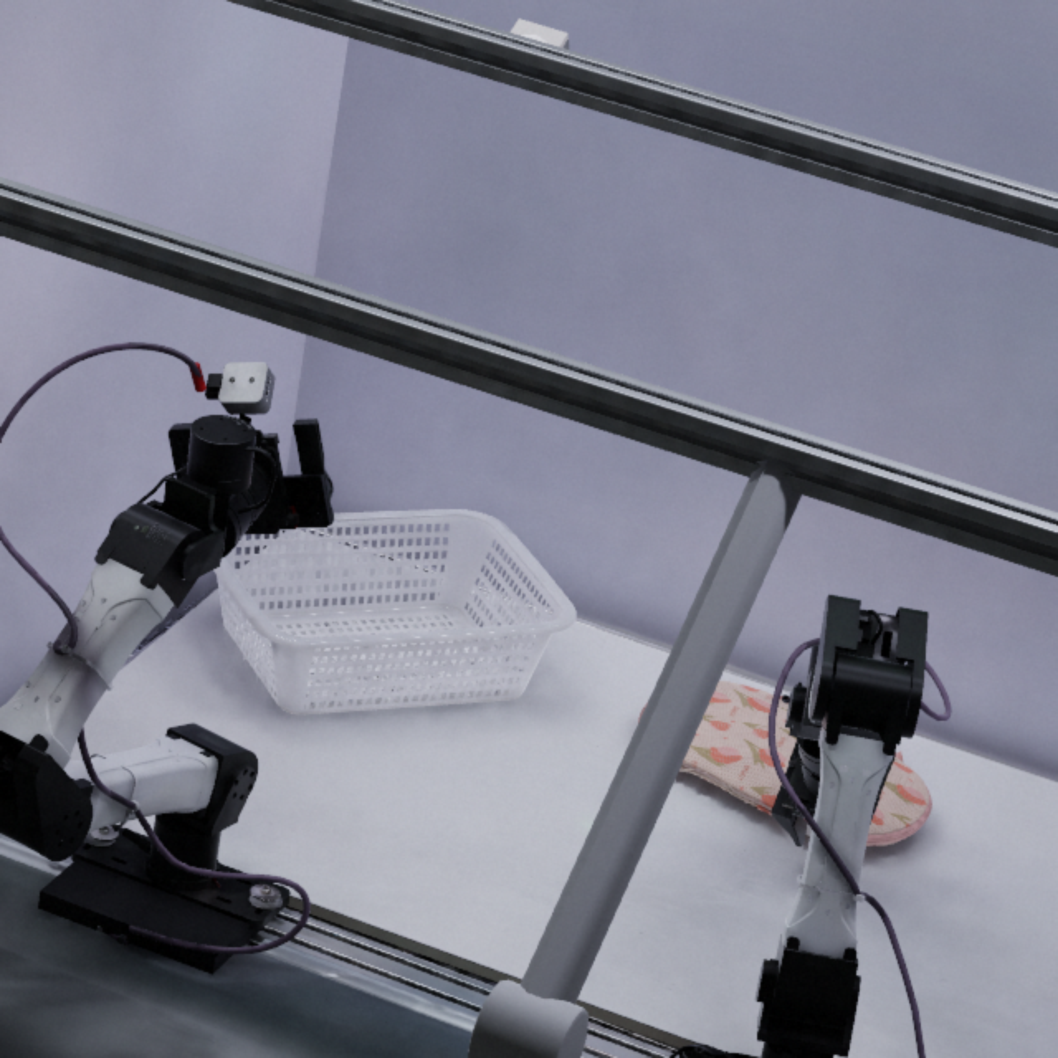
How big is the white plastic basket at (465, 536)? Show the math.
True size ≈ 35.9 cm
Edge pixels: (223, 620), (566, 596)
Size in pixels = √((566 - 223)² + (620 - 596)²) = 344 px
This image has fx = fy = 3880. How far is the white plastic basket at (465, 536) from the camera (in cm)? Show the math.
Distance from the camera = focal length · true size / size in pixels = 3880 · 35.9 / 344 = 404.9 cm
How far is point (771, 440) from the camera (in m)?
2.471
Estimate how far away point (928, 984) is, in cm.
368.9
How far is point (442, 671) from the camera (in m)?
4.090
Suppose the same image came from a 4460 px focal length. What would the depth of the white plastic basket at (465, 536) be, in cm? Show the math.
Distance from the camera = focal length · true size / size in pixels = 4460 · 35.9 / 344 = 465.4 cm
